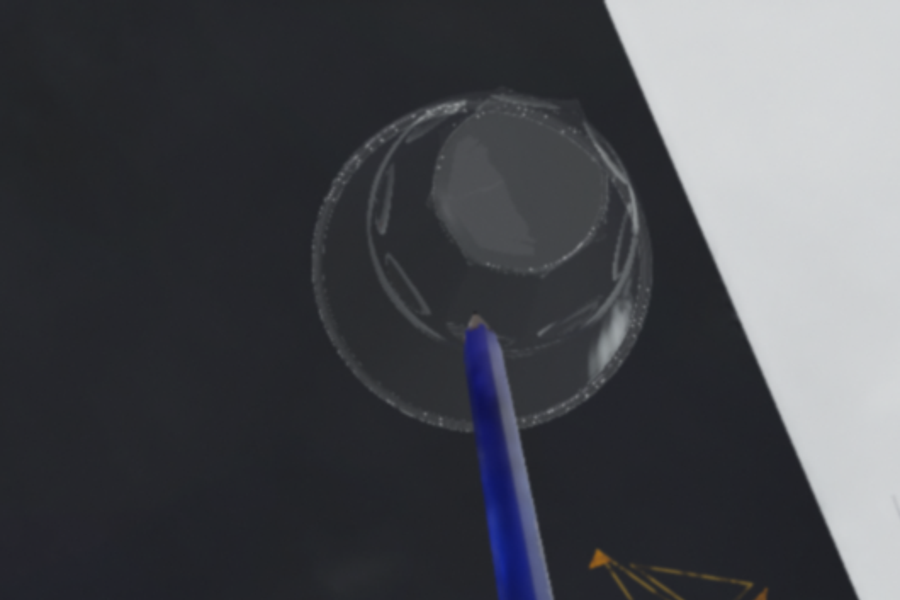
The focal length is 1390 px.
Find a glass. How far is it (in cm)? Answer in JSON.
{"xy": [405, 228], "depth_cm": 39.2}
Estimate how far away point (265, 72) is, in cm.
43.6
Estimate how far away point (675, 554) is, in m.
0.455
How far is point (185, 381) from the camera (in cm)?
47.2
